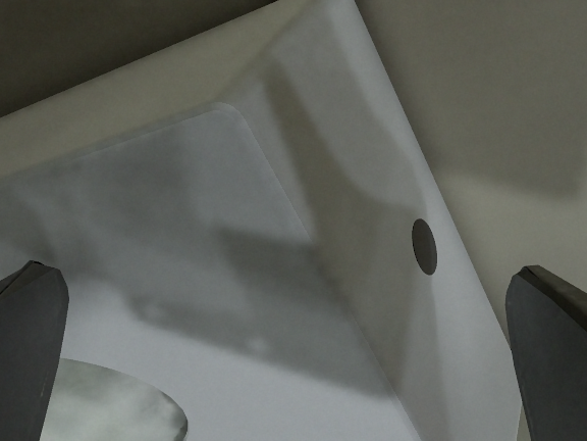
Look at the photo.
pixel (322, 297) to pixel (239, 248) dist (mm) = 17
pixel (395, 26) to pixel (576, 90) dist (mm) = 41
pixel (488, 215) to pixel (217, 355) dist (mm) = 77
